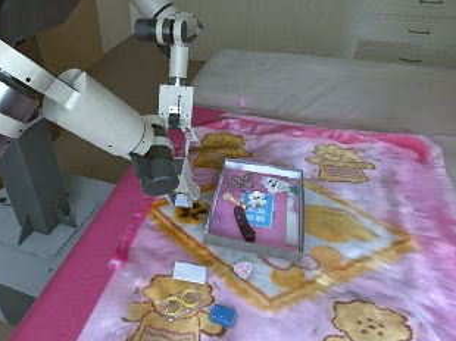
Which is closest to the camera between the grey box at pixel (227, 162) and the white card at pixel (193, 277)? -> In this photo, of the grey box at pixel (227, 162) and the white card at pixel (193, 277), the one closer to the camera is the white card.
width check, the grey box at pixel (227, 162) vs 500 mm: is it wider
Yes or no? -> no
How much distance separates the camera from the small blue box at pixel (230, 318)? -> Measured from the camera, the small blue box at pixel (230, 318) is 696 mm away.
